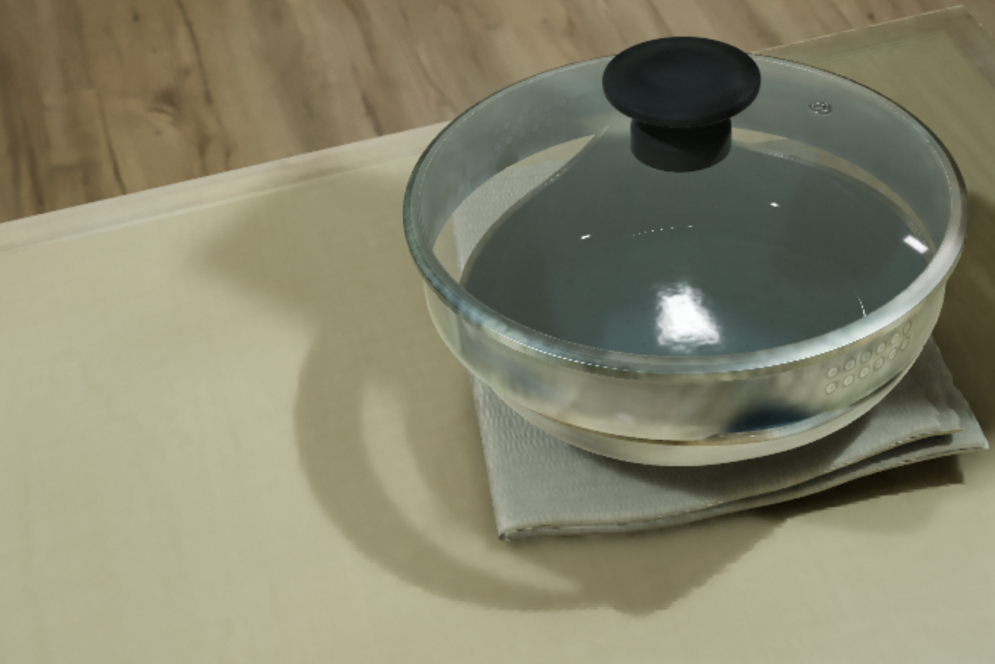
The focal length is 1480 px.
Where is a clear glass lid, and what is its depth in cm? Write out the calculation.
Location: (572, 258)
Endpoints: (423, 288), (965, 183)
Size in pixels = √((965 − 423)² + (288 − 183)²) = 552 px
Real size ≈ 19.8 cm
Distance from the camera = focal length × real size ÷ size in pixels = 1480 × 19.8 ÷ 552 = 53.1 cm
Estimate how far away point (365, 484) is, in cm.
57.2
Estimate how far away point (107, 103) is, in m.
1.933
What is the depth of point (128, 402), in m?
0.602
